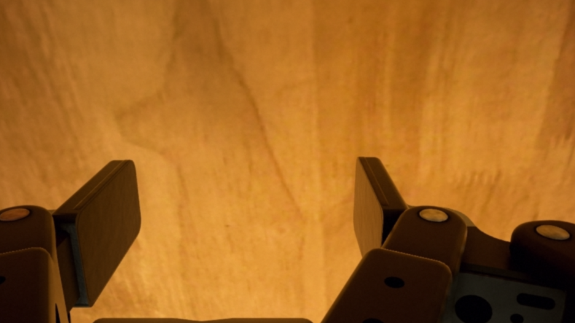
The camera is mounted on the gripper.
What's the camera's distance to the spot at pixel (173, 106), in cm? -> 16.0 cm.
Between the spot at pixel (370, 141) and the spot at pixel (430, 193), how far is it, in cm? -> 3.3 cm.
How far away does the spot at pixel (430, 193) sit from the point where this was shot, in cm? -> 17.6 cm.
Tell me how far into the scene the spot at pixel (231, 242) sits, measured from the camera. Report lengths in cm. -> 19.3 cm.
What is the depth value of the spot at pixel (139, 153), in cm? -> 17.0 cm.
